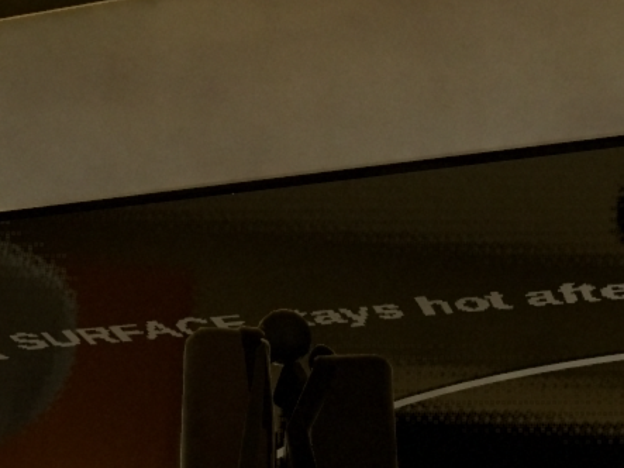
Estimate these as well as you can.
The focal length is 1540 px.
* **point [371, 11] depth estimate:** 156 mm
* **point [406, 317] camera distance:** 174 mm
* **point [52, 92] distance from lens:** 167 mm
